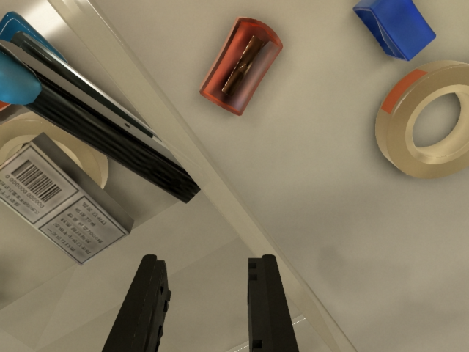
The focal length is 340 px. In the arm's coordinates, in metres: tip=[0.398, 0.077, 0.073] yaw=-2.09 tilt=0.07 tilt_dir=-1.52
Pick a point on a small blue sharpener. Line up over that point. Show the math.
Small blue sharpener: pixel (404, 21)
Spot straight below the gripper: (210, 170)
Offset right in the picture: about 0.070 m
Offset up in the picture: about 0.063 m
Picture right, in the arm's axes = (cos(yaw), sin(yaw)) = (cos(-2.09), sin(-2.09)) = (-0.496, -0.868)
Picture up, in the arm's axes = (-sin(yaw), cos(yaw)) = (0.868, -0.496)
Move = offset right * picture right + offset up * picture up = 0.070 * (-0.496, -0.868) + 0.063 * (0.868, -0.496) = (0.020, -0.092) m
New position = tip + move = (0.398, 0.077) + (0.020, -0.092) = (0.418, -0.015) m
Length of the move = sqrt(0.020^2 + (-0.092)^2) = 0.094 m
Lined up before the move (within 0.02 m)? 0.094 >= 0.02, so no
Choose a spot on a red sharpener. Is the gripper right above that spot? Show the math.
Red sharpener: pixel (234, 62)
Spot straight below the gripper: (210, 170)
Offset right in the picture: about 0.010 m
Offset up in the picture: about 0.048 m
Picture right, in the arm's axes = (cos(yaw), sin(yaw)) = (cos(-2.09), sin(-2.09)) = (-0.496, -0.868)
Picture up, in the arm's axes = (-sin(yaw), cos(yaw)) = (0.868, -0.496)
Move = offset right * picture right + offset up * picture up = 0.010 * (-0.496, -0.868) + 0.048 * (0.868, -0.496) = (0.037, -0.032) m
New position = tip + move = (0.398, 0.077) + (0.037, -0.032) = (0.435, 0.045) m
Length of the move = sqrt(0.037^2 + (-0.032)^2) = 0.049 m
Lined up (within 0.02 m)? 0.049 >= 0.02, so no
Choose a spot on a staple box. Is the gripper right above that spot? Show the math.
Staple box: pixel (80, 226)
Spot straight below the gripper: (210, 170)
Offset right in the picture: about -0.053 m
Offset up in the picture: about -0.013 m
Picture right, in the arm's axes = (cos(yaw), sin(yaw)) = (cos(-2.09), sin(-2.09)) = (-0.496, -0.868)
Picture up, in the arm's axes = (-sin(yaw), cos(yaw)) = (0.868, -0.496)
Move = offset right * picture right + offset up * picture up = -0.053 * (-0.496, -0.868) + (-0.013) * (0.868, -0.496) = (0.015, 0.052) m
New position = tip + move = (0.398, 0.077) + (0.015, 0.052) = (0.413, 0.129) m
Length of the move = sqrt(0.015^2 + 0.052^2) = 0.054 m
Lined up (within 0.02 m)? 0.054 >= 0.02, so no
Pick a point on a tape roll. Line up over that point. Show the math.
Tape roll: pixel (395, 119)
Spot straight below the gripper: (210, 170)
Offset right in the picture: about 0.076 m
Offset up in the picture: about 0.026 m
Picture right, in the arm's axes = (cos(yaw), sin(yaw)) = (cos(-2.09), sin(-2.09)) = (-0.496, -0.868)
Picture up, in the arm's axes = (-sin(yaw), cos(yaw)) = (0.868, -0.496)
Move = offset right * picture right + offset up * picture up = 0.076 * (-0.496, -0.868) + 0.026 * (0.868, -0.496) = (-0.015, -0.079) m
New position = tip + move = (0.398, 0.077) + (-0.015, -0.079) = (0.383, -0.002) m
Length of the move = sqrt((-0.015)^2 + (-0.079)^2) = 0.080 m
Lined up before the move (within 0.02 m)? 0.080 >= 0.02, so no
